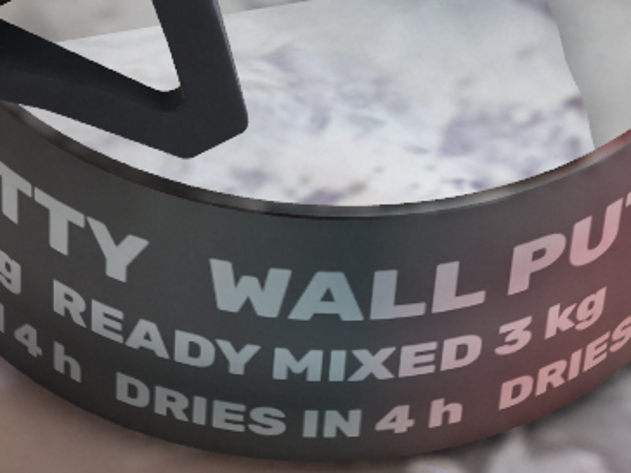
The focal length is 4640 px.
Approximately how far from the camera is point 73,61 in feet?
2.75

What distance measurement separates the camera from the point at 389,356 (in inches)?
35.64

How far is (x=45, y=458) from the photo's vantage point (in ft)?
3.04

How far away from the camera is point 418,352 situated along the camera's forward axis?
906 millimetres

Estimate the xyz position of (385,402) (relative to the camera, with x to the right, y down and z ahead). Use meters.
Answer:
(0.014, 0.033, 0.916)

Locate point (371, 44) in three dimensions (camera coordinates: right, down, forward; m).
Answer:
(0.012, -0.041, 0.990)

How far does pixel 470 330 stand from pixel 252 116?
0.09m

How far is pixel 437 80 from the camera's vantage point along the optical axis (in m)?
0.98

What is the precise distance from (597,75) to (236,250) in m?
0.14

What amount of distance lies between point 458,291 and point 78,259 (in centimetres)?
7.4

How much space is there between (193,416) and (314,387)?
27 millimetres

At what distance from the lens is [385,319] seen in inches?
35.32

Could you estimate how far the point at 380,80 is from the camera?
3.219 feet

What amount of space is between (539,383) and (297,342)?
0.188 feet

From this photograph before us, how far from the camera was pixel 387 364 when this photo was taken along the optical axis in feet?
2.98

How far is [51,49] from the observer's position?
2.739ft

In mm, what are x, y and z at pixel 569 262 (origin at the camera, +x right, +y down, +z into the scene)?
(50, 5, 907)
